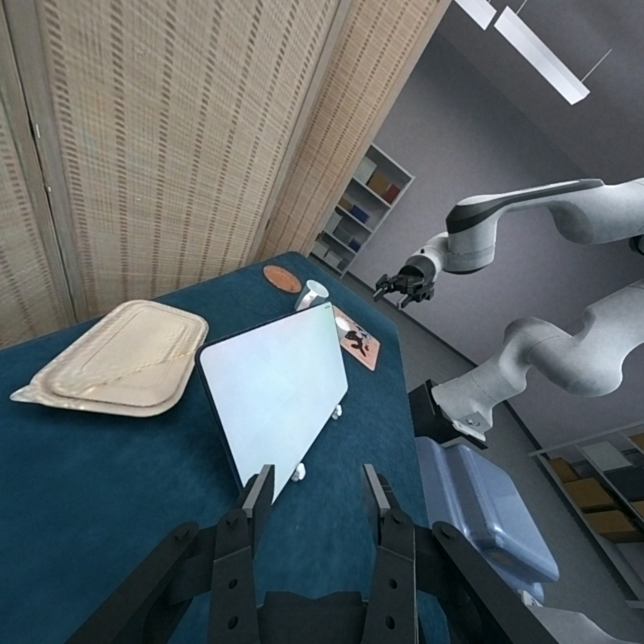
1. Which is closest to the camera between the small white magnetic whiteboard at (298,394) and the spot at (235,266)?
the small white magnetic whiteboard at (298,394)
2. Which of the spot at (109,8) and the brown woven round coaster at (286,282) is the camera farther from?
the brown woven round coaster at (286,282)
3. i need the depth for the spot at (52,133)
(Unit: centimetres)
roughly 31.9 centimetres
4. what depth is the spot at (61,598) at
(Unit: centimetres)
roughly 15.2 centimetres
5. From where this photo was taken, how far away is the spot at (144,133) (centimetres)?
roughly 38.2 centimetres
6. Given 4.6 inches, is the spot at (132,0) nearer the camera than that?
no
